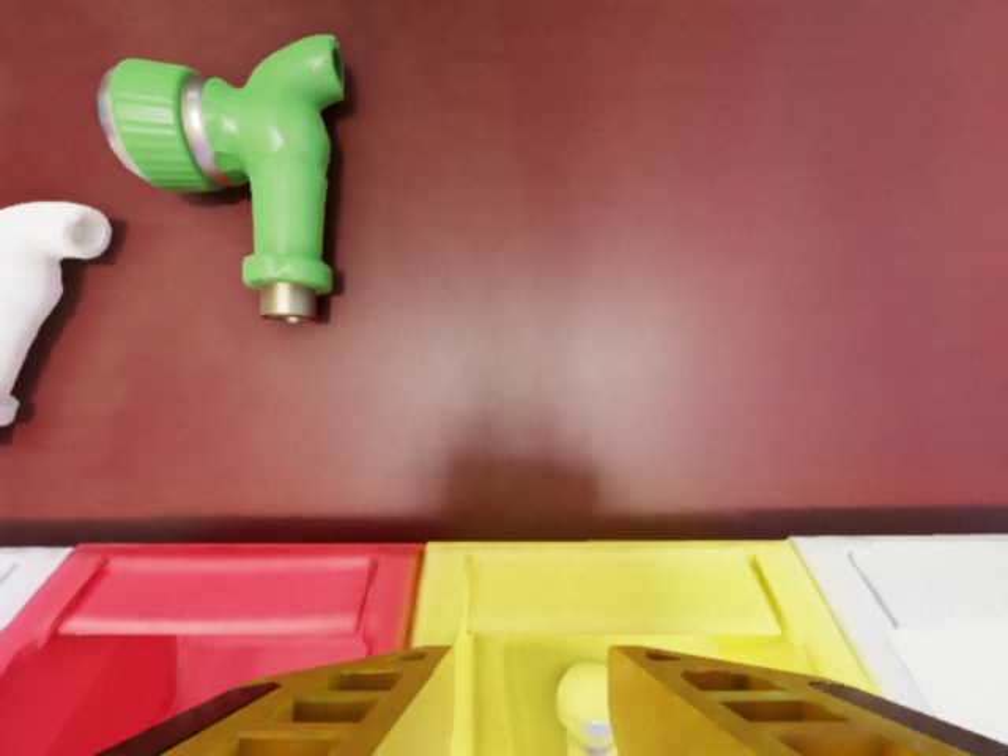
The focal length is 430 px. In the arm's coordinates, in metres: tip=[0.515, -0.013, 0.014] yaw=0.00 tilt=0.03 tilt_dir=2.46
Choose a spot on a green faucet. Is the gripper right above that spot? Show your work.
Green faucet: pixel (285, 128)
Going straight down, the gripper lands at: (525, 572)
Offset right in the picture ≈ -0.085 m
Offset up in the picture ≈ 0.150 m
Picture right, in the arm's axes = (cos(yaw), sin(yaw)) = (cos(0.00), sin(0.00)) = (1.000, 0.000)
Picture up, in the arm's axes = (-sin(yaw), cos(yaw)) = (0.000, 1.000)
Move = offset right × picture right + offset up × picture up = -0.085 × (1.000, 0.000) + 0.150 × (0.000, 1.000) = (-0.085, 0.150) m
Target = tip + move = (0.515, -0.013) + (-0.085, 0.150) = (0.430, 0.137) m
Length of the move = √((-0.085)² + 0.150²) = 0.172 m
Lined up (within 0.02 m)? 0.172 ≥ 0.02, so no
